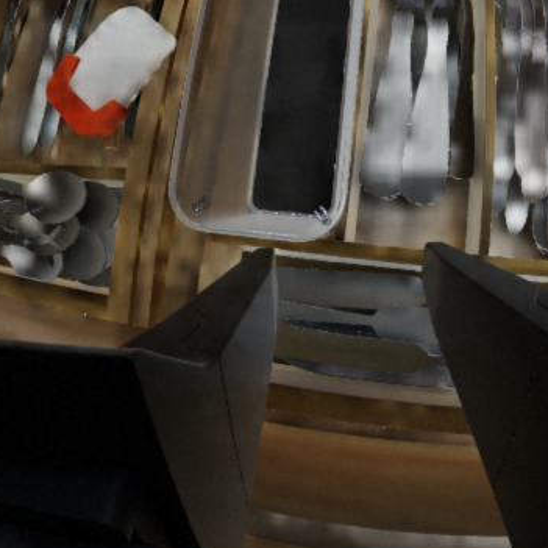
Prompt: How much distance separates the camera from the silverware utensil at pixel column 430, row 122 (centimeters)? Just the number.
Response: 23.5

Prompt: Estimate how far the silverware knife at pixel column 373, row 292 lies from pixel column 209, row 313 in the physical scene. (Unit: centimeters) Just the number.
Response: 17.3

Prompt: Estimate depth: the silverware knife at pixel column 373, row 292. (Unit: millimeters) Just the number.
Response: 237

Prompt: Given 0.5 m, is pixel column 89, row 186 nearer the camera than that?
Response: yes

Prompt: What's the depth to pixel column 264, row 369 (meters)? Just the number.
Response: 0.092

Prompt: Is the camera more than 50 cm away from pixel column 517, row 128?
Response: no

